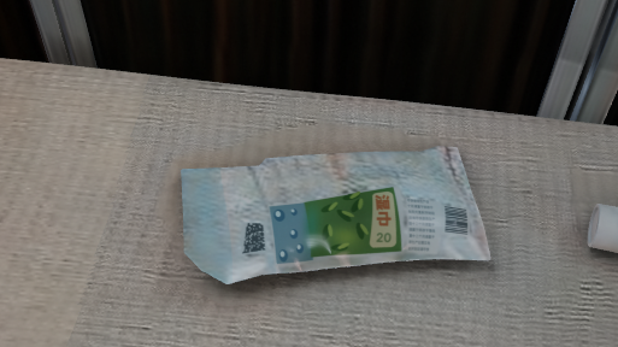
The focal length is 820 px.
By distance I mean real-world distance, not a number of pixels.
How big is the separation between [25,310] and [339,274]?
8.24 inches

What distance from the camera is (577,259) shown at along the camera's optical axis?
57.0 centimetres

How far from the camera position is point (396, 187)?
1.830ft

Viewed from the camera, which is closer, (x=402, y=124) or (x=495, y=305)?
(x=495, y=305)

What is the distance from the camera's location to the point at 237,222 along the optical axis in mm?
553

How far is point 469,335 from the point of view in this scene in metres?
0.532

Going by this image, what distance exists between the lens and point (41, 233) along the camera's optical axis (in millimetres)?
579

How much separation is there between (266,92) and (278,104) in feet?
0.057

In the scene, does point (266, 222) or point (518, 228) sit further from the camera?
point (518, 228)

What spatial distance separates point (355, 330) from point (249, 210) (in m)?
0.108

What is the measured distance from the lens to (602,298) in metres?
0.550

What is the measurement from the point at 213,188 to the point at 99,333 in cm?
12.8

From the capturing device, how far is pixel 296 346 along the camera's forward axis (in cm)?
52.6

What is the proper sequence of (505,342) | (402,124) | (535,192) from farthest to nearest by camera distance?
(402,124)
(535,192)
(505,342)

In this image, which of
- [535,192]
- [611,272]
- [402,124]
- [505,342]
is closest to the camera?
[505,342]

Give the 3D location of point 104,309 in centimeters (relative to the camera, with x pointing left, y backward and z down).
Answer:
(13.5, -53.8, 8.9)

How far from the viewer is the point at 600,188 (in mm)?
608

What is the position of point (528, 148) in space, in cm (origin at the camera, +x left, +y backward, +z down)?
(-16.7, -63.2, -1.9)

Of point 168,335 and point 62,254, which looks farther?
point 62,254

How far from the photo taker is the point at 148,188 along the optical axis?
0.606m

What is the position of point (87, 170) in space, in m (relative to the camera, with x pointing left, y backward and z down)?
(0.167, -0.617, -0.002)

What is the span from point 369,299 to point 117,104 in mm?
263

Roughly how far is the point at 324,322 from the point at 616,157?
262mm
